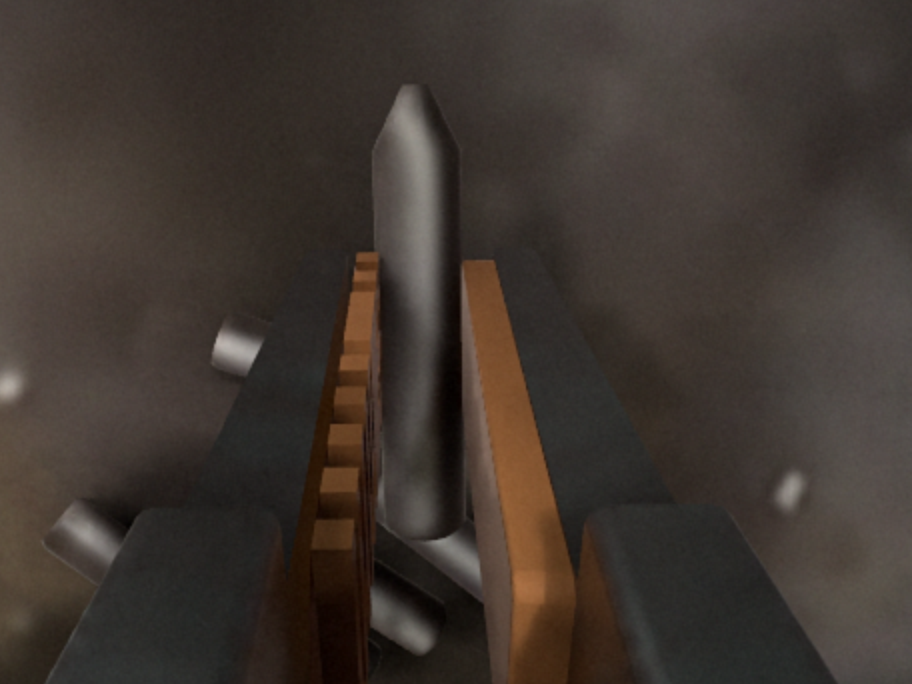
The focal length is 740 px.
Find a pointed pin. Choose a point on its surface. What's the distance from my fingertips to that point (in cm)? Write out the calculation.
Where the fingertips would meet: at (420, 322), depth ≈ 7.3 cm
Pointed pin: at (425, 417), depth ≈ 7.0 cm
Forward = object depth − fingertip depth = 7.0 − 7.3 = -0.3 cm
Right of the fingertips ≈ 0.0 cm
Down from the fingertips ≈ 0.9 cm
Total distance = √(forward² + right² + down²) = √((-0.3)² + 0.0² + 0.9²) = 0.9 cm
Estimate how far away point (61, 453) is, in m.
0.11
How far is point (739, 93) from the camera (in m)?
0.10
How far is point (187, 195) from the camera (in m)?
0.11
